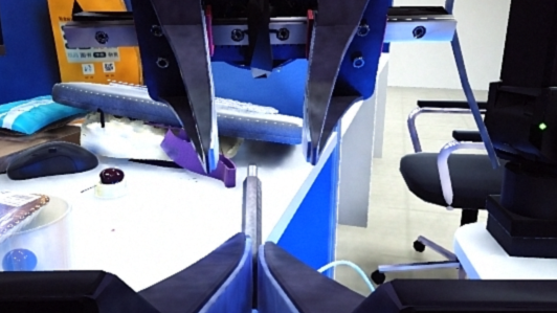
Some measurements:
### quick check: the turquoise packet at (x=26, y=123) or the spot at (x=488, y=202) closer to cam?
spot at (x=488, y=202)

### Please report the distance between the lens and the dark grey pouch at (x=112, y=101). In cm, please.
69.7

### Give me the difference in range between the spot at (x=297, y=159) and the black computer mouse at (x=37, y=165), the first being farther. In cm, please.
11.6

